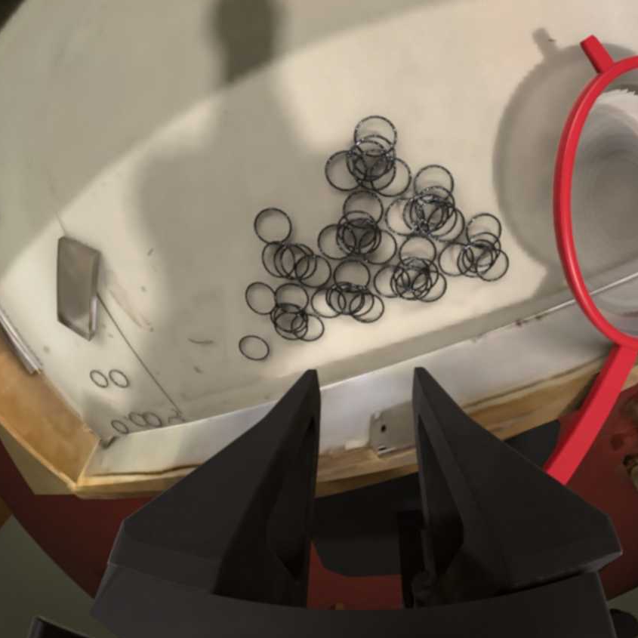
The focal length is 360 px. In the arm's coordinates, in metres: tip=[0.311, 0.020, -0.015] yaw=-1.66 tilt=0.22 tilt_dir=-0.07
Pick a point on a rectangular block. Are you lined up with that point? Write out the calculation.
Rectangular block: pixel (80, 263)
Going straight down, the gripper lands at: (366, 300)
Error right in the image ≈ -0.169 m
Error up in the image ≈ 0.033 m
Image right, in the arm's axes = (cos(yaw), sin(yaw)) = (cos(-1.66), sin(-1.66)) = (-0.089, -0.996)
Image up, in the arm's axes = (-sin(yaw), cos(yaw)) = (0.996, -0.089)
Move = error right × image right + error up × image up = -0.169 × (-0.089, -0.996) + 0.033 × (0.996, -0.089) = (0.048, 0.165) m
Target = tip + move = (0.311, 0.020) + (0.048, 0.165) = (0.359, 0.185) m
Distance to move = √(0.048² + 0.165²) = 0.172 m
Lined up (within 0.02 m)? 0.172 ≥ 0.02, so no
